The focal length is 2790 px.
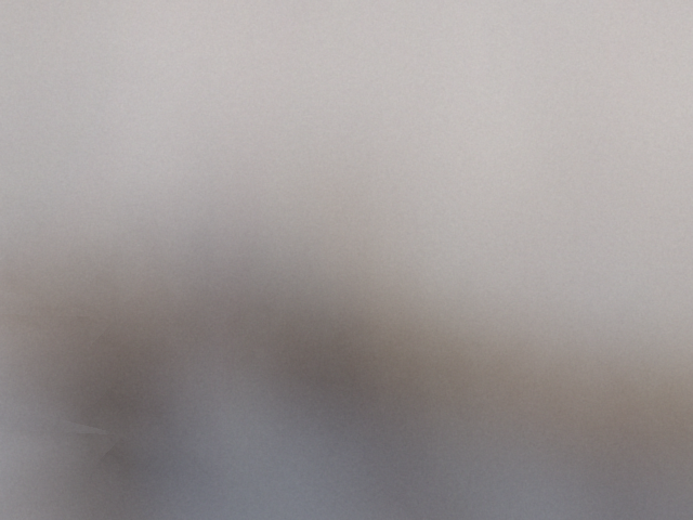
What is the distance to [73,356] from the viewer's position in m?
2.06

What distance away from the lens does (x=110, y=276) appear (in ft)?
6.62

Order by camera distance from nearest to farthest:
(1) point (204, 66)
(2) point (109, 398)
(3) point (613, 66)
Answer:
(3) point (613, 66)
(1) point (204, 66)
(2) point (109, 398)

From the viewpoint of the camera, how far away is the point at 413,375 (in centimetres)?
195.2

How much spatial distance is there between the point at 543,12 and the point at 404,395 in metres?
0.31

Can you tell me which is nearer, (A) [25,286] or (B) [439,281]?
(B) [439,281]

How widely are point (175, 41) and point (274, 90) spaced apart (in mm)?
78

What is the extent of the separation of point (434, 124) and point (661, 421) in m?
0.25

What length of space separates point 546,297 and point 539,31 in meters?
0.19

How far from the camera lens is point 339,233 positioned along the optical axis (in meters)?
1.93

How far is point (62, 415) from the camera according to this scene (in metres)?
2.08

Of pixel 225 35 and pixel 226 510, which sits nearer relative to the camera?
pixel 225 35

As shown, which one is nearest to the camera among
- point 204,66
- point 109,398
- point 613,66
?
point 613,66

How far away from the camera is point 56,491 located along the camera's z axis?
2110mm

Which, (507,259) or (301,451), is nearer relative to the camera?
(507,259)

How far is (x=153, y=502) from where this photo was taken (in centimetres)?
208.4

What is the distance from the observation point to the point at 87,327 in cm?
204.3

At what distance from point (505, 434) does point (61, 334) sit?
13.66 inches

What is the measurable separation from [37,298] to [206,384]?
14.1 cm

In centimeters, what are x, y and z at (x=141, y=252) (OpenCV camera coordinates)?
(-14.7, -0.5, 200.2)

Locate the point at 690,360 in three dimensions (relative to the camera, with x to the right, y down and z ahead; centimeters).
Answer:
(22.9, 6.7, 185.9)

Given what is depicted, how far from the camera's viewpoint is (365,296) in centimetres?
194.3

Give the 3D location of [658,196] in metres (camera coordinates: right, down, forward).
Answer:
(0.204, -0.041, 1.822)
